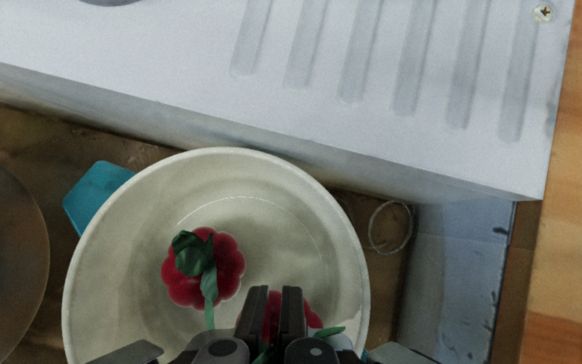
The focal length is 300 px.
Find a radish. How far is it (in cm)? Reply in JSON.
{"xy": [196, 264], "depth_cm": 10.3}
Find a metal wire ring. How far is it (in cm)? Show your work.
Location: (370, 228)
Edges: (390, 201), (390, 254)
Span in the image = 254 − 201 = 53 px
Real span ≈ 3.3 cm
Depth = focal length × real span / span in the image = 300 × 3.3 / 53 = 18.7 cm
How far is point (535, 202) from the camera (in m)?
0.104
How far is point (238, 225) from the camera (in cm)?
18.4
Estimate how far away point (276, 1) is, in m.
0.104
